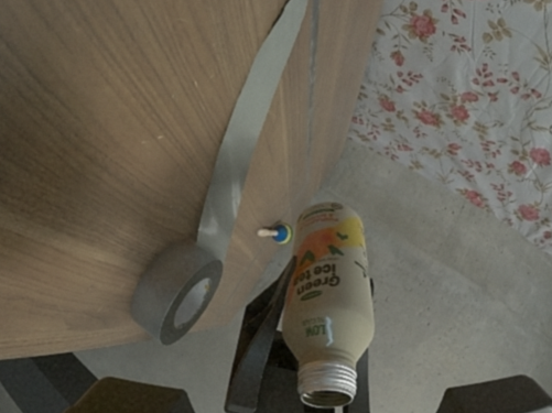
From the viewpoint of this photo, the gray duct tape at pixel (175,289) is 32 centimetres away.
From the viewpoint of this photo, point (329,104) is 62 centimetres away.
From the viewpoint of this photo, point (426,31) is 51 centimetres away.
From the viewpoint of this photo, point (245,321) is 25 centimetres away.
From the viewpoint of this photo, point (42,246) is 17 centimetres away.
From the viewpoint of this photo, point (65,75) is 13 centimetres away.
